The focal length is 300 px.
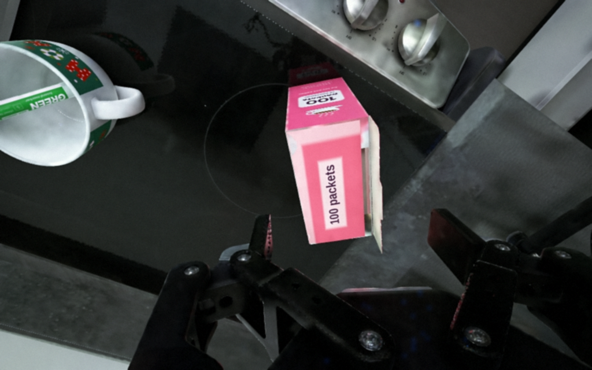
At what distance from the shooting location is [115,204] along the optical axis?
17.81 inches

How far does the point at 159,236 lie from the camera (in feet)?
1.590

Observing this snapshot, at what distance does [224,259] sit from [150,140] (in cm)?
33.8

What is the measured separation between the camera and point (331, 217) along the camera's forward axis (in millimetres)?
280

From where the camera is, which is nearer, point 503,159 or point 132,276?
point 503,159

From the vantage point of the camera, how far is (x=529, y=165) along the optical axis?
0.430 metres

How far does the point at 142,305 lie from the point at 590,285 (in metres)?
0.653

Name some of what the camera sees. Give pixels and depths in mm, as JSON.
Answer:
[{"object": "pink box", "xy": [333, 143], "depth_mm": 243}, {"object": "stove knob", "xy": [421, 33], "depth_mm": 339}]

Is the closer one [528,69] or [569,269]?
[569,269]

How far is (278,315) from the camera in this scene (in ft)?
0.305

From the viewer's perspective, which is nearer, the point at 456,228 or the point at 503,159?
the point at 456,228

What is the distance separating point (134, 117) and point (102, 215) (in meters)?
0.183

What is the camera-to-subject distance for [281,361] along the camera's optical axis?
0.075m

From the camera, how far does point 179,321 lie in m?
0.084

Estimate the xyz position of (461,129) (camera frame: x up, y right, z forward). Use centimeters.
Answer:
(7.5, 22.6, 40.2)

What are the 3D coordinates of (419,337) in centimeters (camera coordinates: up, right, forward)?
(-4.1, 3.3, 7.9)

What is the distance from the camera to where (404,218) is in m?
0.477

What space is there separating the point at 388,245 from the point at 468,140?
0.685 ft
